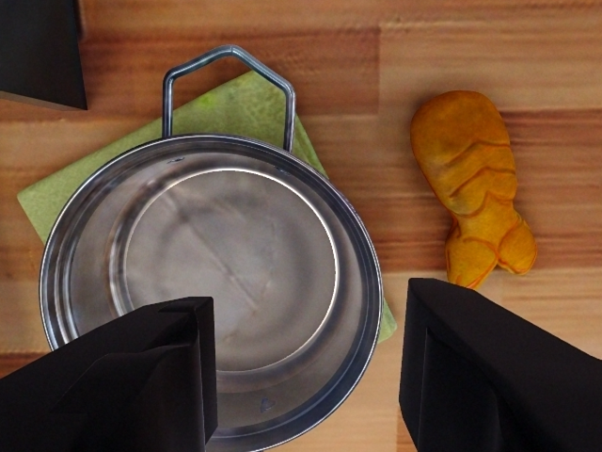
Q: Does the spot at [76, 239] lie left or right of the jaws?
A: Left
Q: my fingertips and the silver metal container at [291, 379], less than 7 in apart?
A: Yep
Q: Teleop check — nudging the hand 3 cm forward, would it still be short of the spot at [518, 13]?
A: Yep
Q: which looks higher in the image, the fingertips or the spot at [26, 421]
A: The fingertips
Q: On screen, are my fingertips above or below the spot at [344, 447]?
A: Above
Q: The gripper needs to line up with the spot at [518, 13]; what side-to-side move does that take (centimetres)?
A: 7.5 cm to the right
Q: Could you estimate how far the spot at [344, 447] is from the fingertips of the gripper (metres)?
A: 0.121 m
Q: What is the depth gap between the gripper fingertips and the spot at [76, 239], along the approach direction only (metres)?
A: 0.046 m
